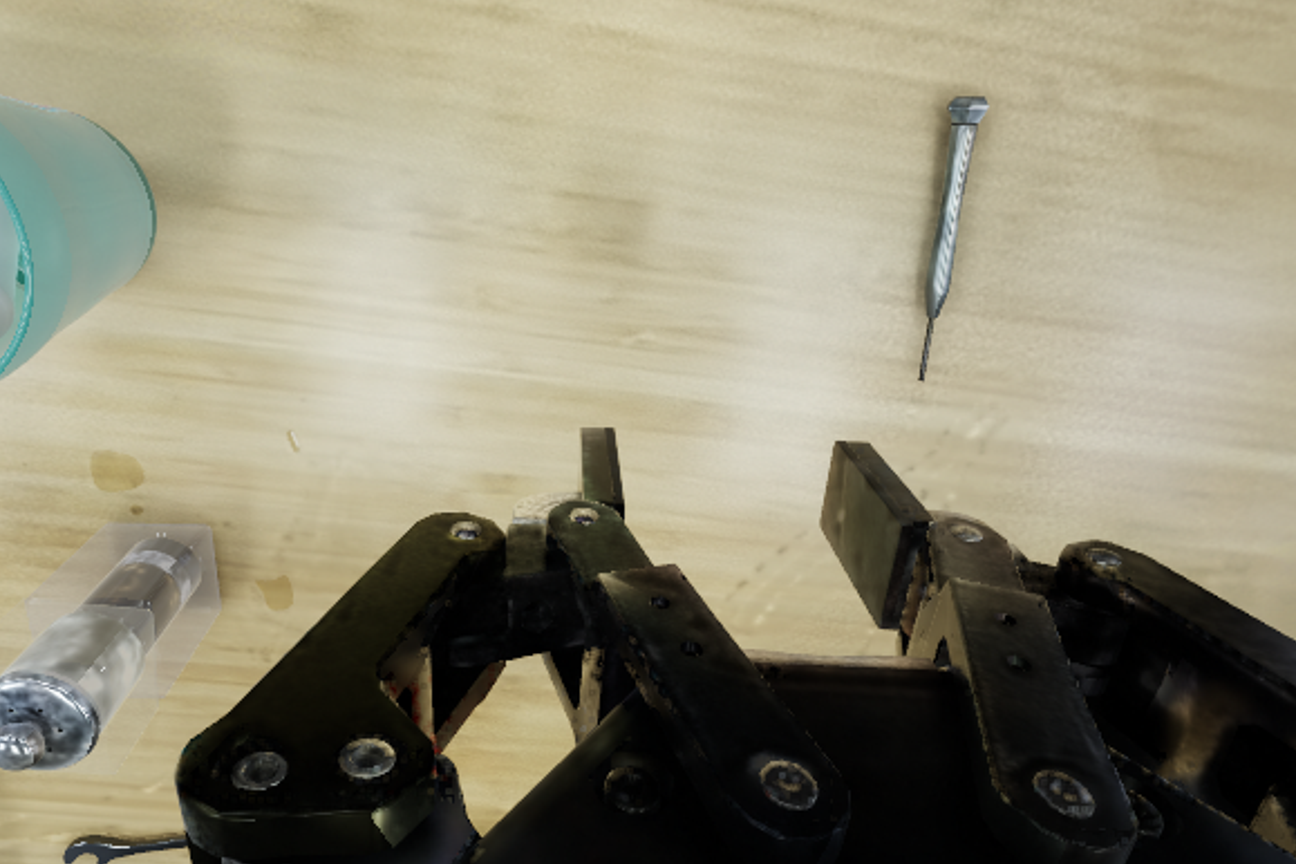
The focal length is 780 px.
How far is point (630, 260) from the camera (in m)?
0.253
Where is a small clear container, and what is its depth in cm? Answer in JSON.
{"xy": [63, 703], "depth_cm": 20.7}
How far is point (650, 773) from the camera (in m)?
0.080
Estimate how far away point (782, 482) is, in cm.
28.3
